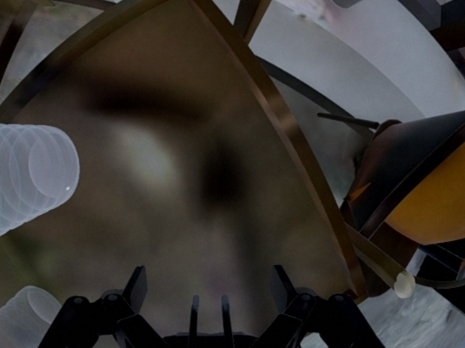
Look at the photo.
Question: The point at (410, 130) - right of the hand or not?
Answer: yes

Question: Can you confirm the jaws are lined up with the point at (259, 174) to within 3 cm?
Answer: no

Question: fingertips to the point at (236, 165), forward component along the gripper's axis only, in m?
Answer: approx. 0.005 m

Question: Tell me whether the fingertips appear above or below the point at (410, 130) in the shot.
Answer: below

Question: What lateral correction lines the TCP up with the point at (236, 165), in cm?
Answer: right 1.9 cm

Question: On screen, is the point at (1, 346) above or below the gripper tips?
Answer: below

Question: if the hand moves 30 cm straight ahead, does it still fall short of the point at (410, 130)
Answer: no

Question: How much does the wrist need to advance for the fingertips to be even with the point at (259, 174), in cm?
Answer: approx. 0.5 cm

